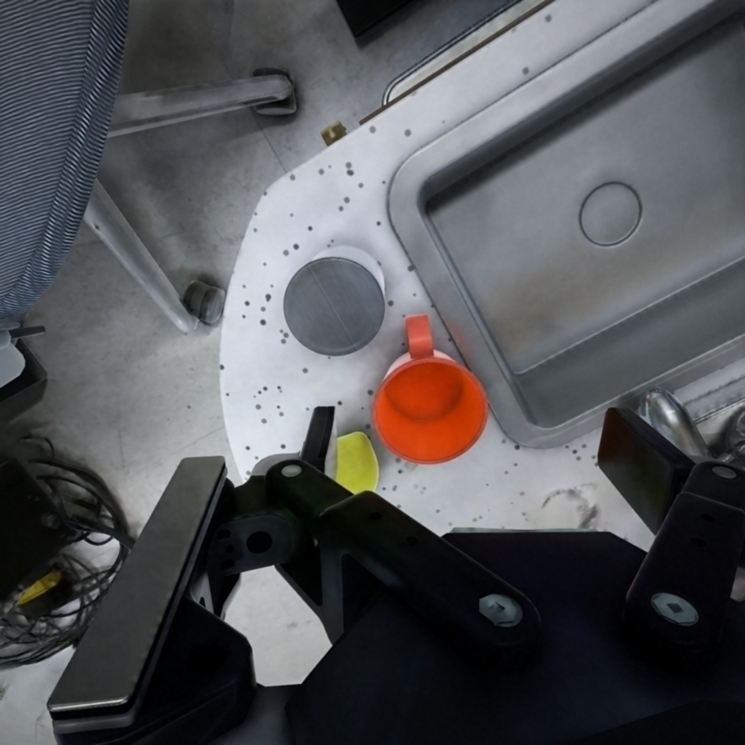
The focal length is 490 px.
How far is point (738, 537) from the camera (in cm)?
8.5
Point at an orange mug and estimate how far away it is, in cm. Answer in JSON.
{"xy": [442, 397], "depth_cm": 28.3}
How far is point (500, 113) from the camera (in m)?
0.235
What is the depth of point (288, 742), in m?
0.064
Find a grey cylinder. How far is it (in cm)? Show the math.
Position in the image: (339, 316)
Endpoints: (283, 300), (384, 300)
Apparent span = 384 - 283 = 101 px
Actual span ≈ 4.3 cm
Depth = focal length · actual span / apparent span = 490 · 4.3 / 101 = 20.9 cm
